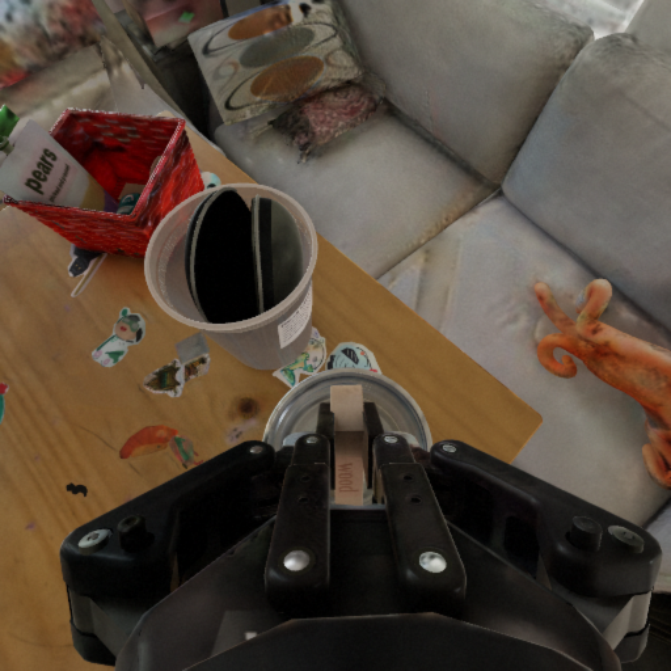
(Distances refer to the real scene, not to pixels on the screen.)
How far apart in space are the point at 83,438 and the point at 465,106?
3.907 ft

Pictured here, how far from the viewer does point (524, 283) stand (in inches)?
39.54

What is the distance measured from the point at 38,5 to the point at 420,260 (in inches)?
49.48

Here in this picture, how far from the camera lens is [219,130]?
4.360 feet

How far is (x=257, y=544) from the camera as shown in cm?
8.0

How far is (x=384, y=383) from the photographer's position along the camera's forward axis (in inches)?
8.88

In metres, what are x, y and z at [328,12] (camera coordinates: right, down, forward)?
(-0.023, -1.018, 1.141)

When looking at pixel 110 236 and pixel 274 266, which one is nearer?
pixel 274 266

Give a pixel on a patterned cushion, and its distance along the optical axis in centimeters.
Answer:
(237, 70), 110.5 centimeters

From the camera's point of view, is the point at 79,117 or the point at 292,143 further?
the point at 292,143

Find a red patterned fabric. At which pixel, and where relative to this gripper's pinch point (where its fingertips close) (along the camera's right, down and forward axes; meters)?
(325, 125), offset (-0.037, -0.721, 1.001)

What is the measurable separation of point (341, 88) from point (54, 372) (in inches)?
49.39

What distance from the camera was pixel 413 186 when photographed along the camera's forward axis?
45.07 inches

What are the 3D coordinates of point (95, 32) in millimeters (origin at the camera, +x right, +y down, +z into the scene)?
(-694, -876, 1045)

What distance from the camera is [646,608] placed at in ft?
0.25

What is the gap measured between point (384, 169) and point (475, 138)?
27.7cm

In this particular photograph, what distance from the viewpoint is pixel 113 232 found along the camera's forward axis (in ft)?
1.18

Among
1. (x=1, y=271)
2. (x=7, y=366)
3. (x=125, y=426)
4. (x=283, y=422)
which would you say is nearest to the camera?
(x=283, y=422)

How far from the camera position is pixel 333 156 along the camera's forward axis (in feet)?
3.98
